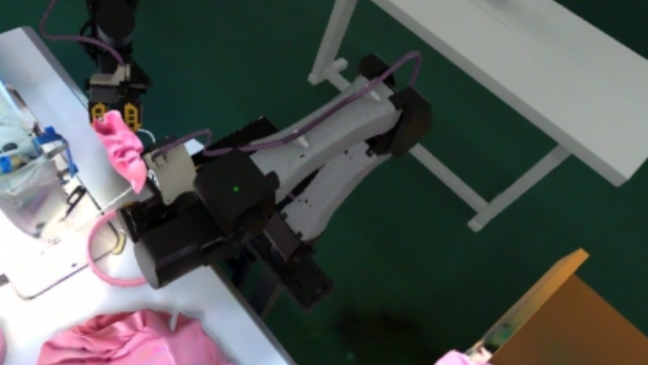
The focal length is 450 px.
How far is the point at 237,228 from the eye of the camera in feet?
1.508

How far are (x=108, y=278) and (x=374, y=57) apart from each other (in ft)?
1.831

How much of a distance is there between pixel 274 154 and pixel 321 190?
8.09 inches

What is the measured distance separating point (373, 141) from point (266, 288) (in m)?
0.466

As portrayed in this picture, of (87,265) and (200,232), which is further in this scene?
(87,265)

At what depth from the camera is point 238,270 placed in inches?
52.94

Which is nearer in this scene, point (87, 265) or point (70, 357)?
point (70, 357)

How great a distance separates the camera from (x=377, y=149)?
606 millimetres

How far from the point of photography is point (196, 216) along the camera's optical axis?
485 millimetres

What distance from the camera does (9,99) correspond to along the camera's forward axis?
62.9cm

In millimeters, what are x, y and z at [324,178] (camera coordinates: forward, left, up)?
(667, 4, 5)

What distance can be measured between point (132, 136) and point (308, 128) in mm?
375

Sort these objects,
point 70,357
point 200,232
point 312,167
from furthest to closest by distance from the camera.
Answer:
point 70,357 → point 312,167 → point 200,232

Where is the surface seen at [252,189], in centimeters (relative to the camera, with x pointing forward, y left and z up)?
(45.6, 7.4, -0.7)

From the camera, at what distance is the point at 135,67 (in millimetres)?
1005

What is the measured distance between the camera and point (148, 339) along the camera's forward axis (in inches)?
25.41

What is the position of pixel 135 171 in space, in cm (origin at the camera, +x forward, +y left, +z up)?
(68.3, 30.1, 1.7)

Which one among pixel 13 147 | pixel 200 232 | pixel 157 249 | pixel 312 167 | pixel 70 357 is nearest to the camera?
pixel 157 249

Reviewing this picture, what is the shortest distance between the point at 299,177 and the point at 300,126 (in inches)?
2.18

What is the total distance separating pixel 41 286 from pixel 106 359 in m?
0.205

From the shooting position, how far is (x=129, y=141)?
0.690m

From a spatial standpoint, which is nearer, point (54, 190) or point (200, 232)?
point (200, 232)

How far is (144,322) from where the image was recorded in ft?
2.213
